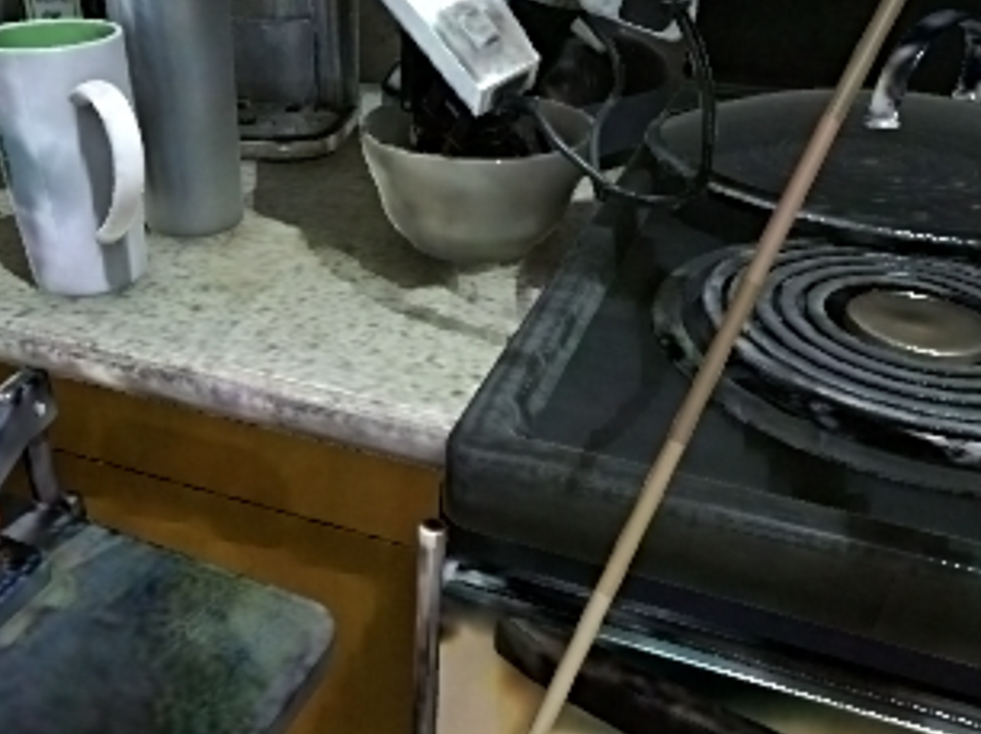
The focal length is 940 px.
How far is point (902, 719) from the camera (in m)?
0.324
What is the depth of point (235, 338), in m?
0.547
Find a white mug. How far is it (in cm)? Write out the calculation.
Pixel: (75, 213)
Edge pixels: (41, 19), (108, 291)
Apparent span = sqrt((108 - 41)**2 + (291 - 19)**2) = 280 px
True span ~ 16.5 cm
Depth = focal length * true span / apparent span = 940 * 16.5 / 280 = 55.4 cm
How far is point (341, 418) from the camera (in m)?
0.490
